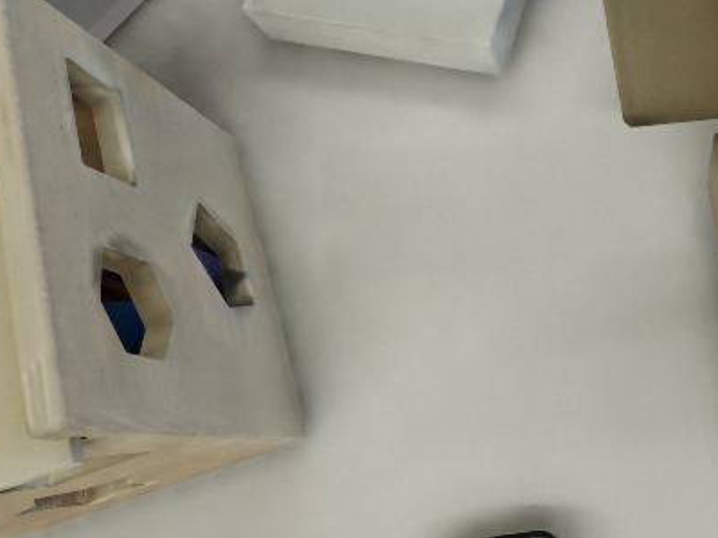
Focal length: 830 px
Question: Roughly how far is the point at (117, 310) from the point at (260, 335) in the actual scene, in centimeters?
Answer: 5.3 cm

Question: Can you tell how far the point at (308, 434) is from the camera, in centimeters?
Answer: 33.7 cm

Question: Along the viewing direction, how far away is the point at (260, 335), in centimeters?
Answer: 32.8 cm

